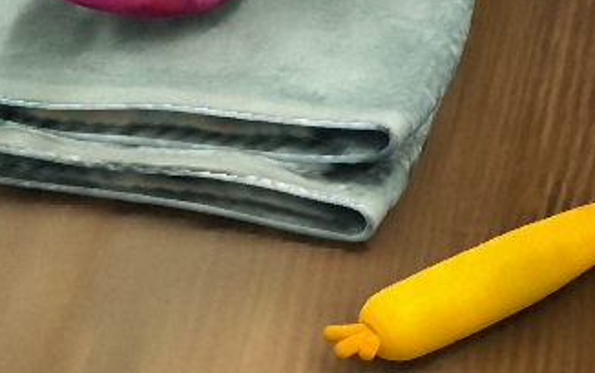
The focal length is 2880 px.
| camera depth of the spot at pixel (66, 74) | 82.1 cm |
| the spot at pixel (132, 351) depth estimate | 76.2 cm |
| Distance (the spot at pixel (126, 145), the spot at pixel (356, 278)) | 7.8 cm |
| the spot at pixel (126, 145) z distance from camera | 81.1 cm |
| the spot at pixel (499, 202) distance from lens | 81.6 cm |
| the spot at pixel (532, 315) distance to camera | 77.7 cm |
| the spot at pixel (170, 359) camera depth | 76.0 cm |
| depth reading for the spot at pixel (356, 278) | 78.8 cm |
